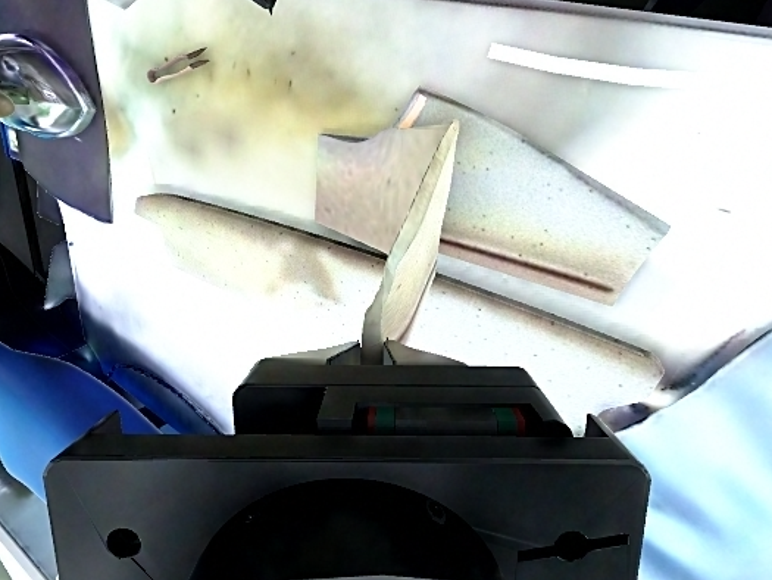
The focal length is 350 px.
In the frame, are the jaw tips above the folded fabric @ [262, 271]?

No.

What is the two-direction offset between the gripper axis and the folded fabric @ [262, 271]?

Shift 5.7 inches to the left and 1.0 inches down.

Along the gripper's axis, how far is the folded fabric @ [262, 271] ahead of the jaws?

The folded fabric @ [262, 271]: 10.8 inches.

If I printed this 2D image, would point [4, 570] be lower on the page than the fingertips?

Yes.

